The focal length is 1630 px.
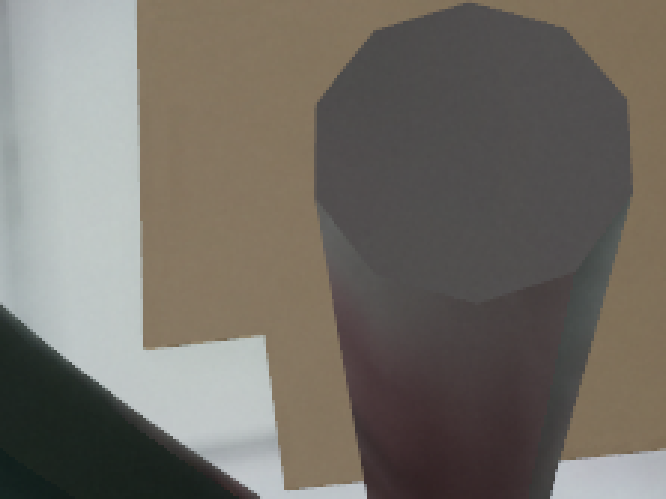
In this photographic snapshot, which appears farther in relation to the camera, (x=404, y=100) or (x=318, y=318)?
(x=318, y=318)

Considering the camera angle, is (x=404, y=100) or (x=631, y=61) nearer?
(x=404, y=100)

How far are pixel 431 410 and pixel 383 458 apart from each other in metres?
0.018

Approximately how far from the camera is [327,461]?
0.518 m

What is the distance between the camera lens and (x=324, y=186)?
0.258 feet

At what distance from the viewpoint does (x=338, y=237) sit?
79 mm

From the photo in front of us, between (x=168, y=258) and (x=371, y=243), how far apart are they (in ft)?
1.576

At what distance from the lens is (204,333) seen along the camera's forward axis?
0.543 metres

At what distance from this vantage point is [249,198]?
1.798 feet

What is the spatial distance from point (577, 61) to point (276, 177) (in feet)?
1.531

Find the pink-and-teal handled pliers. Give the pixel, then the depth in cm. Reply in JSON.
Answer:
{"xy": [470, 124], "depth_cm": 7.9}

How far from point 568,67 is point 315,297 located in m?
0.452

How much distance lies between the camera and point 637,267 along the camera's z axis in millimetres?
494

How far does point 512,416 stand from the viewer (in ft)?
0.314

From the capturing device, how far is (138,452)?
0.185m

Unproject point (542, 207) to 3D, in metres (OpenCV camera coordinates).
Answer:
(0.010, -0.002, 0.077)

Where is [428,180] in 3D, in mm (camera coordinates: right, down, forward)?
(5, -3, 78)
